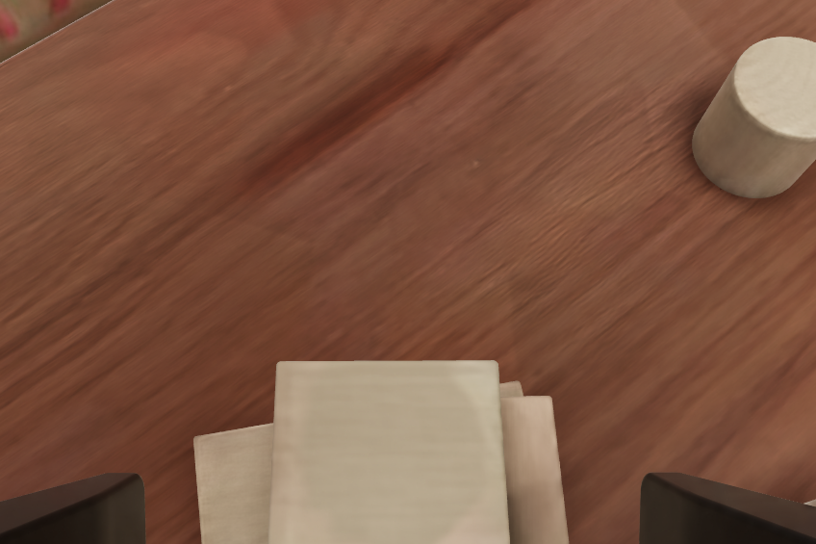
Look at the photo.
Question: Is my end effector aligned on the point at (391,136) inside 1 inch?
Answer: No.

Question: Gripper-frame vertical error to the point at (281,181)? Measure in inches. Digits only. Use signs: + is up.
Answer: +1.6

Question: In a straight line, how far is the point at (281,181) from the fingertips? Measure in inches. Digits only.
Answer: 5.3

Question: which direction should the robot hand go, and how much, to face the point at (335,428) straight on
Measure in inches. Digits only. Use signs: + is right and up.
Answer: -0.3, +0.3

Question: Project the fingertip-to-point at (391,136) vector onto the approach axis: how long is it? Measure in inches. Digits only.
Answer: 5.2

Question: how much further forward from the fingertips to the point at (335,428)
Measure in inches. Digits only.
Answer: 0.3

